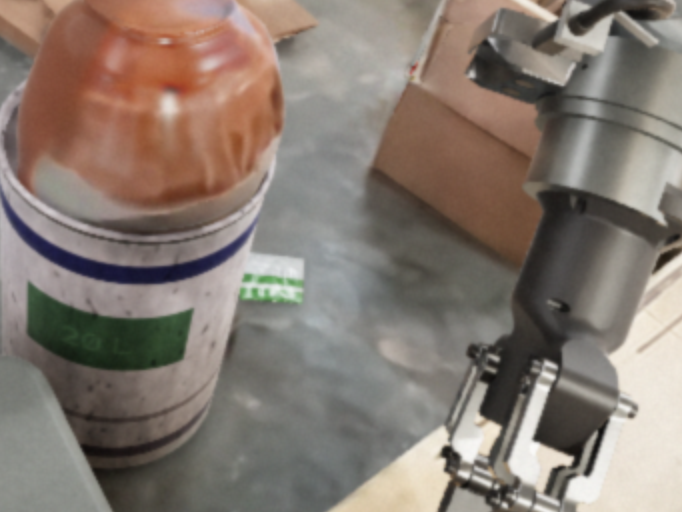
**Can you tell if the orange-brown rounded container at (x=107, y=99) is closer to the camera than the spot at (x=639, y=85)? Return a boolean.**
false

**What is the depth value of the spot at (x=13, y=385) (centimeters)?**
113.8 centimetres

**Please compute the straight-line distance between the spot at (x=13, y=385) and the orange-brown rounded container at (x=107, y=99). I need it in centimeters.**
35.7 centimetres

**Quick one: the spot at (x=165, y=93) or the spot at (x=373, y=79), which is farther out from the camera?**
the spot at (x=373, y=79)

**i need the depth for the spot at (x=497, y=73)
I need it in centimeters.**
44.0 centimetres

**Please tell me the depth of the spot at (x=81, y=101) as seen from the camera. I need it in centimeters.**
99.2 centimetres

**distance camera the spot at (x=127, y=279)
I need it in centimeters.**
110.5 centimetres

